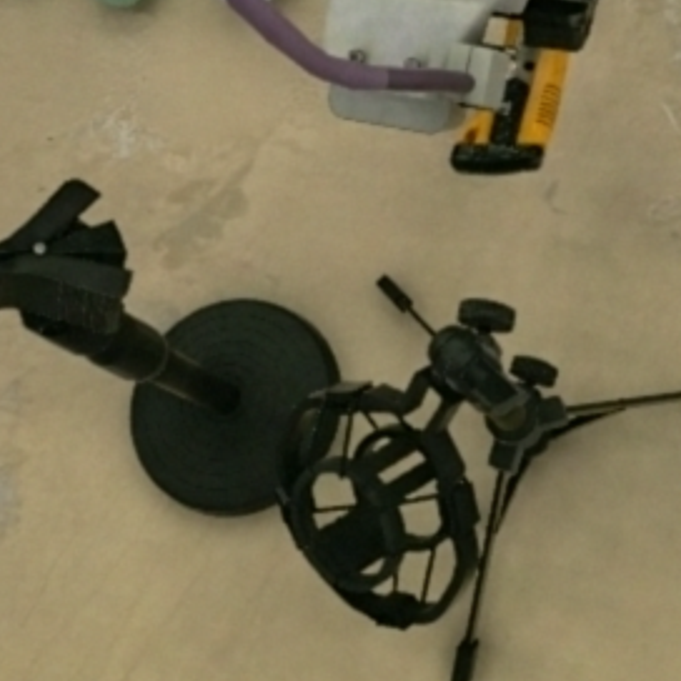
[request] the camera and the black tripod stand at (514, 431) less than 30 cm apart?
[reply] No
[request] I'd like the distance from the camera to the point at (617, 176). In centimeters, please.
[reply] 59.2 cm
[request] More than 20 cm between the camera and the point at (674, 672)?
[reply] Yes
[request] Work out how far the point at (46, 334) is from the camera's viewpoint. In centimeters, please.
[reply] 45.0 cm
